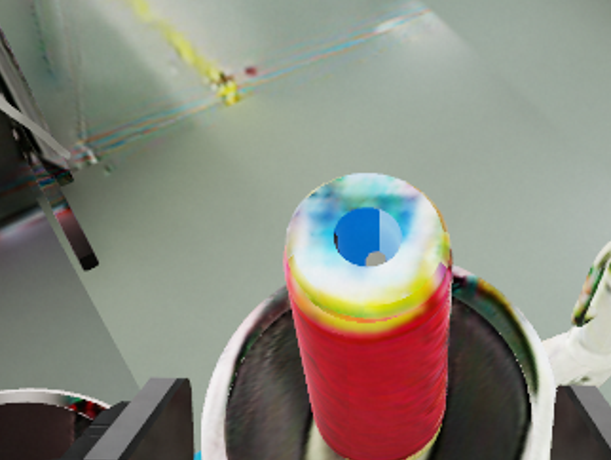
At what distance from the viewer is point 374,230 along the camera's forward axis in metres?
0.19

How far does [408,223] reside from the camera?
183mm

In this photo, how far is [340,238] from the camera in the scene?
0.621ft

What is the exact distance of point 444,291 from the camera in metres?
0.18

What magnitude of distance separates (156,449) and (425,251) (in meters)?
0.08

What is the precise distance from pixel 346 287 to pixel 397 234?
0.066 ft

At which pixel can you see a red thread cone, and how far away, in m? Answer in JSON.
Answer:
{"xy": [359, 373], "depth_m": 0.192}

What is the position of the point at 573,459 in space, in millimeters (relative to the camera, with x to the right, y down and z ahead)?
(48, 41, 129)

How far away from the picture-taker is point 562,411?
0.452 feet

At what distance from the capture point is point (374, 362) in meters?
0.19

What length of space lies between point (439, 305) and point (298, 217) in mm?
40

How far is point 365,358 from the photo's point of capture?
0.605ft

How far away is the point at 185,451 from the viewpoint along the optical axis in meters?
0.15

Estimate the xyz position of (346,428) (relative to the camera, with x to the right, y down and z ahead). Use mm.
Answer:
(13, 60, 227)
